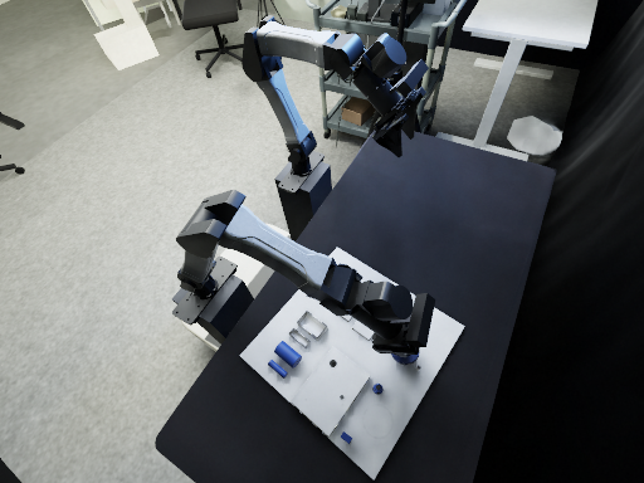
Operator: Guess how far the cart at (425, 28) is from the lens. I need it in centimetres. Format: JSON
Robot: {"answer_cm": 170}
Operator: Which is the more distant of the spot at pixel (105, 443) and the large blue cylinder at (294, 360)? Format: JSON
Robot: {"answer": "spot at pixel (105, 443)"}
Operator: How far is the spot at pixel (320, 316) from where the picture was taken, in centimetres? Format: JSON
Robot: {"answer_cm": 83}
Operator: Can you tell how far the spot at pixel (180, 473) is from the camera, in centimetres? Format: JSON
Robot: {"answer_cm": 140}
Operator: i need the depth for the spot at pixel (379, 228)
I need it in centimetres. Format: JSON
Robot: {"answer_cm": 98}
Operator: Measure the cart at (425, 28) to the large blue cylinder at (294, 360), straight line. I need it in centimetres. Format: JSON
Robot: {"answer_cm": 177}
Operator: From where this photo was taken, how far away is the spot at pixel (247, 346), in centimetres? Format: JSON
Robot: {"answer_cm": 81}
Operator: Compare the depth of the spot at pixel (302, 35) and the spot at pixel (23, 428). Which is farther? Format: JSON
Robot: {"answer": "spot at pixel (23, 428)"}
